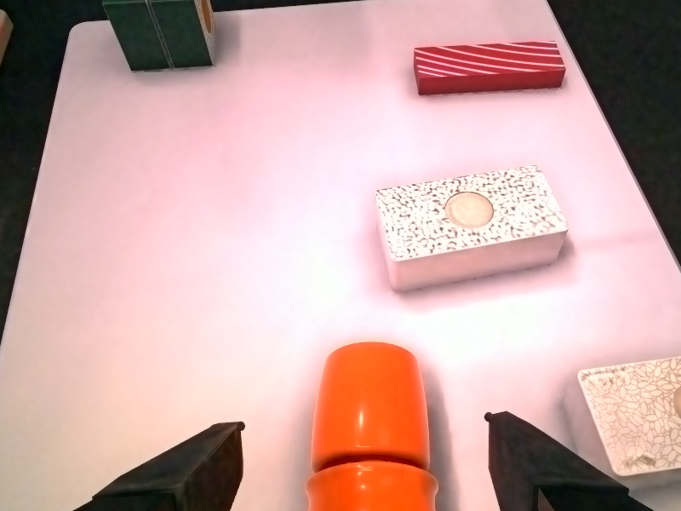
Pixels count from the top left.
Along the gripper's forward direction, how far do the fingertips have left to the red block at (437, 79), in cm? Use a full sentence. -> The fingertips would come level with the red block at (437, 79) after a forward move of 22.0 cm.
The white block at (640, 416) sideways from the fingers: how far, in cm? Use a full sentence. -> The off-center distance of the white block at (640, 416) from the gripper centerline is 8.4 cm right.
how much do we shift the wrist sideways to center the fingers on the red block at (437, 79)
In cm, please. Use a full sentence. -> The sideways correction needed to align the end effector with the red block at (437, 79) is 2.8 cm right.
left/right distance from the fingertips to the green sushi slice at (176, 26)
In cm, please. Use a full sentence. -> I need to move sideways to line up with the green sushi slice at (176, 26), and the move is 10.2 cm left.
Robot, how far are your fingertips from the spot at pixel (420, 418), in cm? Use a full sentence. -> The distance separating the spot at pixel (420, 418) from the fingertips is 5.9 cm.
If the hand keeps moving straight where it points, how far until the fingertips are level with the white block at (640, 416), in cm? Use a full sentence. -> The forward offset of the white block at (640, 416) from the gripper's fingertips along the gripper's axis is 5.0 cm.
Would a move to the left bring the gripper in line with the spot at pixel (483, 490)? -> nope
